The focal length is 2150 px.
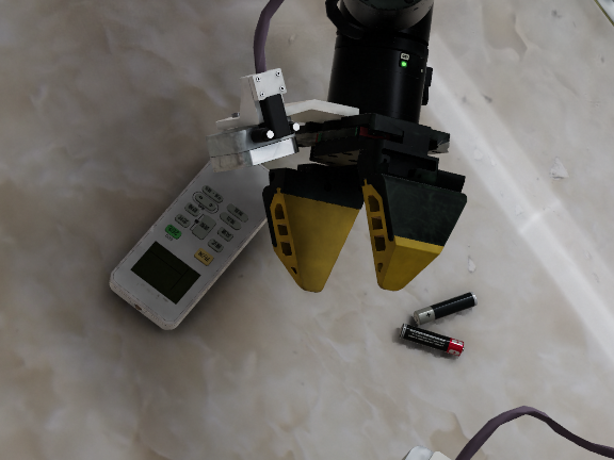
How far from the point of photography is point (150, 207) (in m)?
1.414

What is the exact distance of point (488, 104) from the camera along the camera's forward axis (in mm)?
1481

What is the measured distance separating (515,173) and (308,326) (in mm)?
186

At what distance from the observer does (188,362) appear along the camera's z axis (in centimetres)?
137.7

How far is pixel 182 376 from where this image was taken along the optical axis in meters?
1.373

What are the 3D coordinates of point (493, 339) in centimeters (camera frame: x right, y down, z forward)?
(12.2, 7.2, 141.4)

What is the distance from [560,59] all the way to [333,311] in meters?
0.255

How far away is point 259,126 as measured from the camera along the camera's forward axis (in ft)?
4.065

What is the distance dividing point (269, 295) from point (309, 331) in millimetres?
36

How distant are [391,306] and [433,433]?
90 millimetres

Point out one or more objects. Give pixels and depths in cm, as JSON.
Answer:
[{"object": "black battery", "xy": [432, 341], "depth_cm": 139.7}, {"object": "white remote control", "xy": [199, 237], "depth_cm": 139.1}]

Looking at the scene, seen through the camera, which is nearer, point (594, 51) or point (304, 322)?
point (304, 322)

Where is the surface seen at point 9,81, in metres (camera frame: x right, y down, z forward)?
(-0.199, -0.099, 1.434)

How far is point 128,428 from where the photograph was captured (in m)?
1.354

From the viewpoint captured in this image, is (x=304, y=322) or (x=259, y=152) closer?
(x=259, y=152)

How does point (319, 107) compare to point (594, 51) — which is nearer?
point (319, 107)

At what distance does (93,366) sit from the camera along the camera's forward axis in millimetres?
1366

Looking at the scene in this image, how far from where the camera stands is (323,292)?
1.409m
